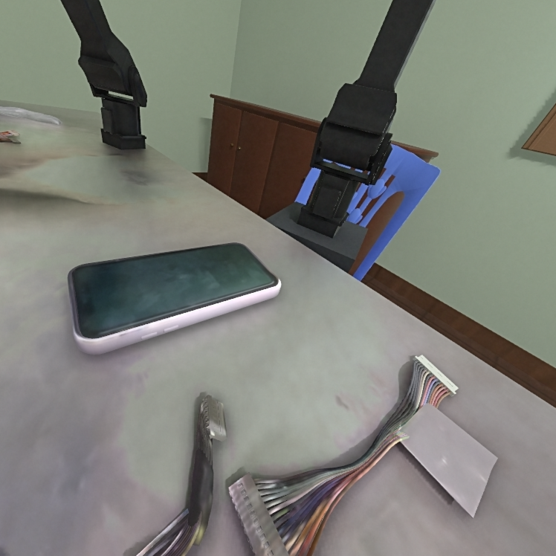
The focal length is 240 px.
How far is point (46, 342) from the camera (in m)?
0.143
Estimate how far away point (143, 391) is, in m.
0.132
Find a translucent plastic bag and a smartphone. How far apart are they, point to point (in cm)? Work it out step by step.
Translucent plastic bag: pixel (6, 110), depth ~ 52.2 cm
Smartphone: pixel (151, 282), depth ~ 18.4 cm
Gap across the image ~ 57.9 cm
Depth gap = 52.2 - 18.4 = 33.8 cm
Distance = sqrt(gap across the image**2 + depth gap**2) = sqrt(57.9**2 + 33.8**2) = 67.0 cm
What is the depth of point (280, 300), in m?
0.216
